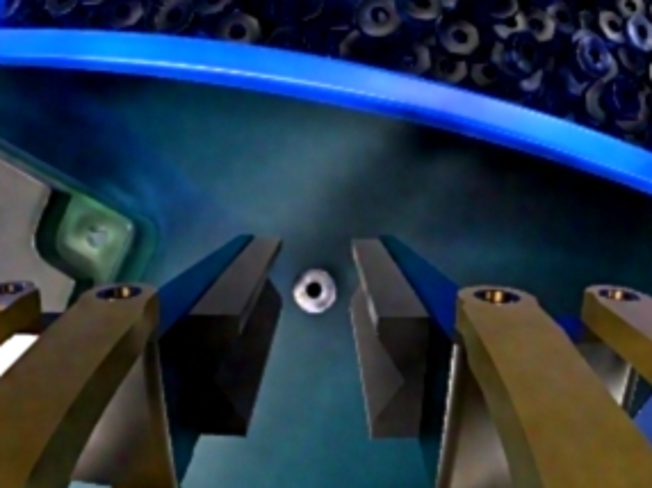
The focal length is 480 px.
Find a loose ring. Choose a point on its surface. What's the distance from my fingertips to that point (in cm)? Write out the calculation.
Where the fingertips would meet: pixel (316, 275), depth ≈ 13.3 cm
Loose ring: pixel (322, 281), depth ≈ 15.8 cm
Ahead = object depth - fingertip depth = 15.8 - 13.3 = 2.5 cm
Right of the fingertips ≈ 0.2 cm
Down from the fingertips ≈ 0.2 cm
Straight-line distance = sqrt(ahead^2 + right^2 + down^2) = sqrt(2.5^2 + 0.2^2 + 0.2^2) = 2.5 cm
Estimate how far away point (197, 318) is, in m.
0.067
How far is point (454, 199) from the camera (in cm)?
16.2
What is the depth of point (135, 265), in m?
0.153
